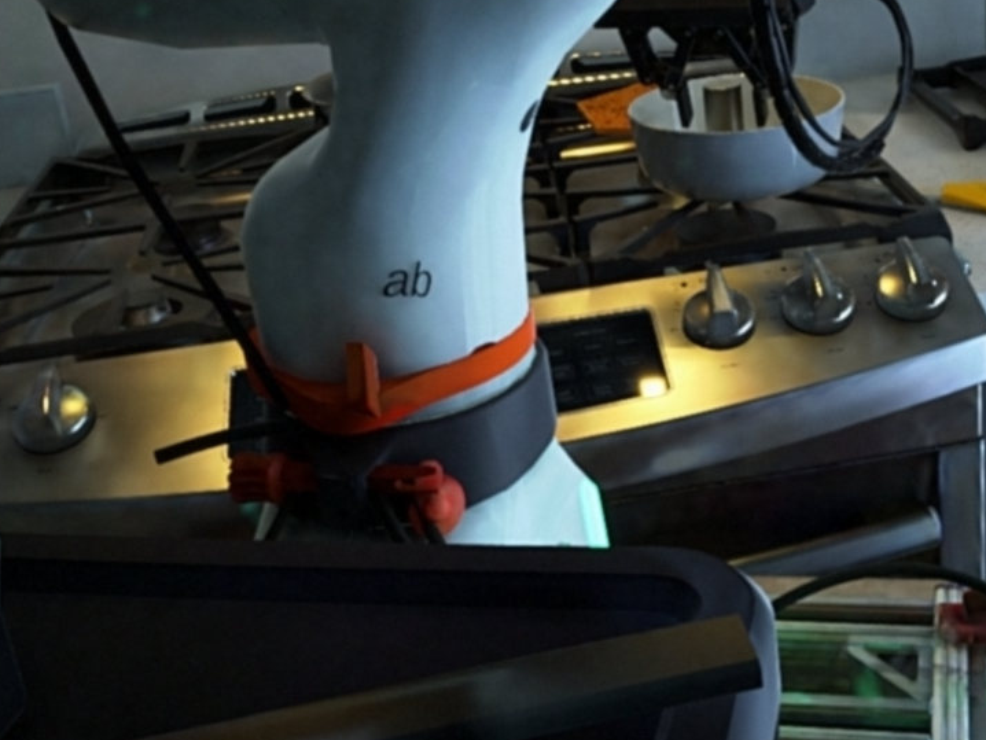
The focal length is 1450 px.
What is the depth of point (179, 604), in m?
0.46
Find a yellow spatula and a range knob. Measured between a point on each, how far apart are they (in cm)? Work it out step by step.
Yellow spatula: at (982, 194), depth ~ 122.3 cm
Range knob: at (724, 306), depth ~ 98.0 cm
Offset in the image plane ~ 24.6 cm
Depth offset = 122.3 - 98.0 = 24.3 cm
Distance = sqrt(offset in the image plane**2 + depth offset**2) = sqrt(24.6**2 + 24.3**2) = 34.6 cm
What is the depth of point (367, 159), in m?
0.52
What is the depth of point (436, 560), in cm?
45.0
